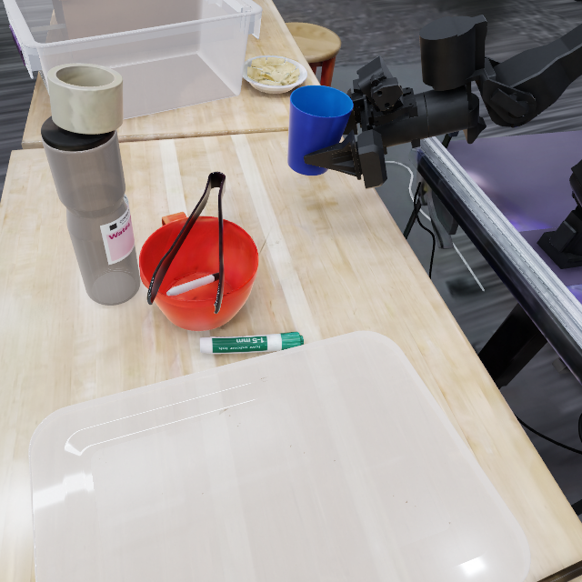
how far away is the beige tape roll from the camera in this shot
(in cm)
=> 40.8 centimeters.
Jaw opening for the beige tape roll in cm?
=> 6.3 centimeters.
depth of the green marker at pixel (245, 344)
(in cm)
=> 54.5 centimeters.
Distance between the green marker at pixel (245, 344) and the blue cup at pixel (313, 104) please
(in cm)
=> 35.3 centimeters.
